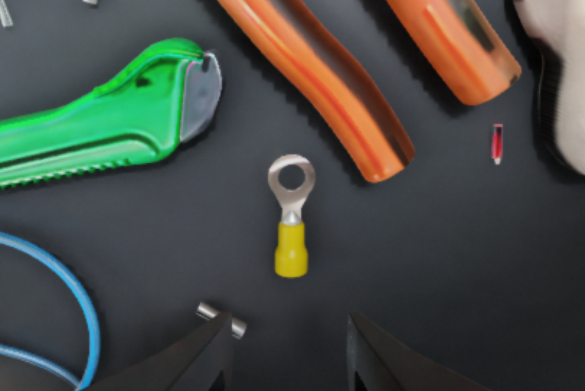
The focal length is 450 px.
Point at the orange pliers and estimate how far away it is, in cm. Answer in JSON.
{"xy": [356, 106], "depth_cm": 13.6}
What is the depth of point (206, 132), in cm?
16.1
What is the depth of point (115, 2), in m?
0.15
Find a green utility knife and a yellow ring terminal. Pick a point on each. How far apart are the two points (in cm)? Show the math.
Green utility knife: at (115, 126), depth ≈ 14.6 cm
Yellow ring terminal: at (293, 260), depth ≈ 16.4 cm
Difference across the image ≈ 7.4 cm
Depth difference = 16.4 − 14.6 = 1.8 cm
Straight-line distance = √(difference across the image² + depth difference²) = √(7.4² + 1.8²) = 7.6 cm
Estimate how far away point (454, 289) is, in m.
0.18
